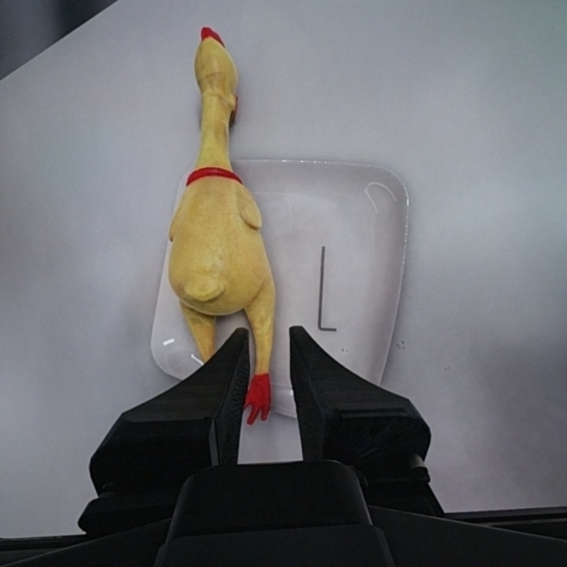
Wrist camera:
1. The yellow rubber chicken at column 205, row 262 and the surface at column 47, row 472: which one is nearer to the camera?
yellow rubber chicken at column 205, row 262
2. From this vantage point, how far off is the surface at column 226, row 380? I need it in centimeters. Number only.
7.2
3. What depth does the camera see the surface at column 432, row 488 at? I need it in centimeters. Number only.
20.3
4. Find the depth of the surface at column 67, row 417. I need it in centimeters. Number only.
31.4
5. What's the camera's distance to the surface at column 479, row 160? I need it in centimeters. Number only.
20.6
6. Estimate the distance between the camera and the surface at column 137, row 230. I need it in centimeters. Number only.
29.9
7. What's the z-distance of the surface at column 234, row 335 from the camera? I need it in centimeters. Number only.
10.7
